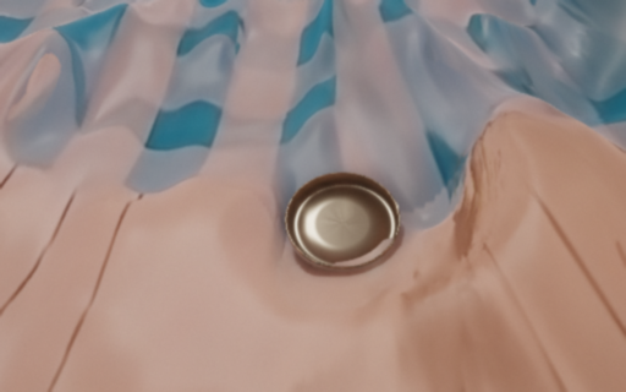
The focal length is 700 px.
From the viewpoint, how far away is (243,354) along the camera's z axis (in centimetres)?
43.1

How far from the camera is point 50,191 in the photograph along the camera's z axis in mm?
535

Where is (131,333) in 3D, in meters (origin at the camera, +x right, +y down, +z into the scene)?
(-0.115, 0.087, 0.443)

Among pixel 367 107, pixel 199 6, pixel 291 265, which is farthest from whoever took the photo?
pixel 199 6

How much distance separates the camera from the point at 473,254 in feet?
1.44

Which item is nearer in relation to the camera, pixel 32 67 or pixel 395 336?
pixel 395 336

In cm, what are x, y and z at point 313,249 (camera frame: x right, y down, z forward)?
(0.0, 3.7, 48.5)

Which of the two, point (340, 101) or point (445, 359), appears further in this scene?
point (340, 101)

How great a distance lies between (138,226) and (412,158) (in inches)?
8.24

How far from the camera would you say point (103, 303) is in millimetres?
459

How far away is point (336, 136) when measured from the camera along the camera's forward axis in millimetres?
563

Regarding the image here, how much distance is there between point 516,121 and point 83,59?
38.2 cm

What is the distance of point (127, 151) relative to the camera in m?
0.57

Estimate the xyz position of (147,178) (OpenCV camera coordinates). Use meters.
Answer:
(-0.131, -0.014, 0.556)

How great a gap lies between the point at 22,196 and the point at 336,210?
23.7 centimetres

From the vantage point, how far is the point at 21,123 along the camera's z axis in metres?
0.57

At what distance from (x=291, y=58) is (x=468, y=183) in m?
0.25

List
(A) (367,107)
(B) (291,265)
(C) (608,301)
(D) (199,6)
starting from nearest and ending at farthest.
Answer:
1. (C) (608,301)
2. (B) (291,265)
3. (A) (367,107)
4. (D) (199,6)

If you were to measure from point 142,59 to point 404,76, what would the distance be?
0.809 feet

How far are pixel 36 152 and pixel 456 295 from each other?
35.2cm

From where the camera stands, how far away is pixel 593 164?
0.46 metres

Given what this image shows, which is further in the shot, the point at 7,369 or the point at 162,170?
the point at 162,170

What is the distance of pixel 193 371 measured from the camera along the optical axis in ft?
1.40
